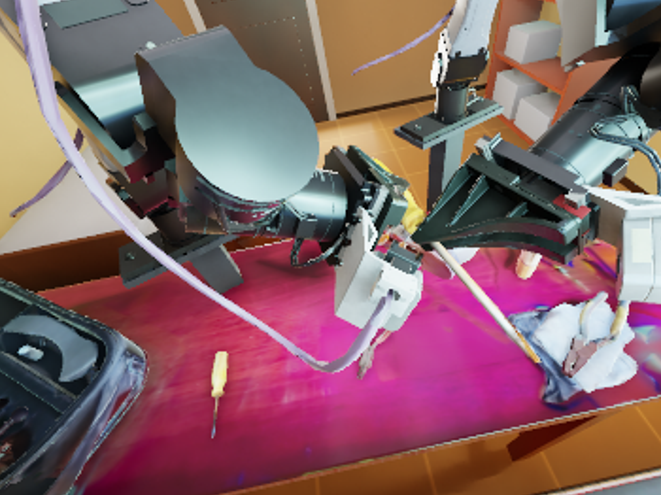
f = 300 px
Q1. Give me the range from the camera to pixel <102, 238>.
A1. Approx. 145.4 centimetres.

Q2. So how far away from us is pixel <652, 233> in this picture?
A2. Approx. 14.2 centimetres.

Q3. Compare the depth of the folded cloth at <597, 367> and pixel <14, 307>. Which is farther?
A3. Pixel <14, 307>.

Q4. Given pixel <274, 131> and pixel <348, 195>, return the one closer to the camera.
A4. Pixel <274, 131>.

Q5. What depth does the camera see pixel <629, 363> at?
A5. Approx. 32.2 centimetres.

